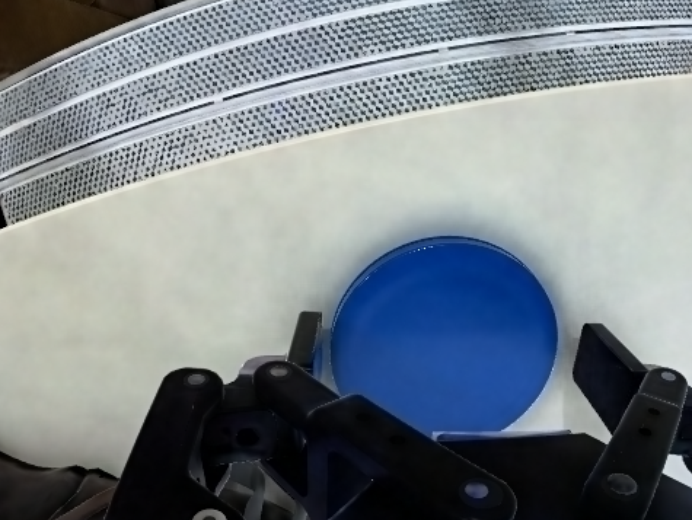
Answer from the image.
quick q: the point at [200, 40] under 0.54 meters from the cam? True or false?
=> true
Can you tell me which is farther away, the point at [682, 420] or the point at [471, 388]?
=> The point at [471, 388] is farther.
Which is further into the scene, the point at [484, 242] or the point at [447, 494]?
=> The point at [484, 242], it's more distant.
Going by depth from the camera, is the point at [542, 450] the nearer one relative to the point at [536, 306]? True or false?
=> true
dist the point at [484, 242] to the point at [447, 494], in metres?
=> Just about 0.101 meters.
